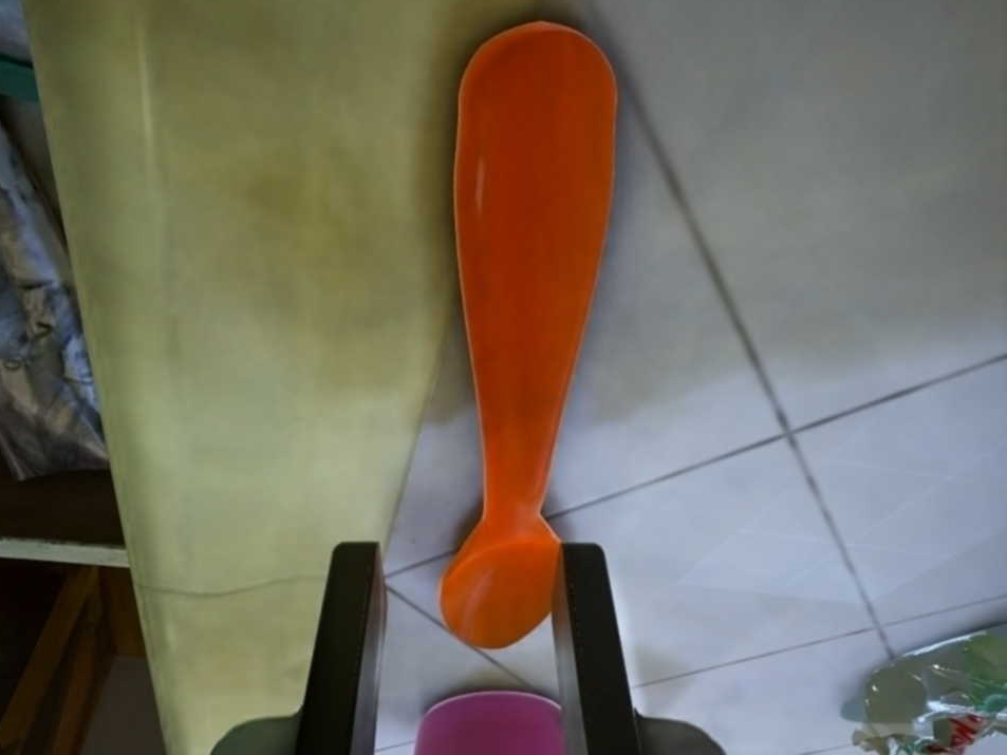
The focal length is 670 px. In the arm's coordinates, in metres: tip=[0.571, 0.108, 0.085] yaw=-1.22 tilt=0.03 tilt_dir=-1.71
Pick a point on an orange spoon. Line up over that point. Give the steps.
Orange spoon: at (523, 134)
Going straight down, the gripper lands at: (462, 430)
Error right in the image ≈ 0.008 m
Error up in the image ≈ 0.068 m
Image right, in the arm's axes = (cos(yaw), sin(yaw)) = (cos(-1.22), sin(-1.22)) = (0.344, -0.939)
Image up, in the arm's axes = (-sin(yaw), cos(yaw)) = (0.939, 0.344)
Move = error right · image right + error up · image up = 0.008 · (0.344, -0.939) + 0.068 · (0.939, 0.344) = (0.067, 0.016) m
Goal = tip + move = (0.571, 0.108) + (0.067, 0.016) = (0.638, 0.124) m
Length of the move = √(0.067² + 0.016²) = 0.069 m
Lined up before the move (within 0.02 m)? 0.069 ≥ 0.02, so no
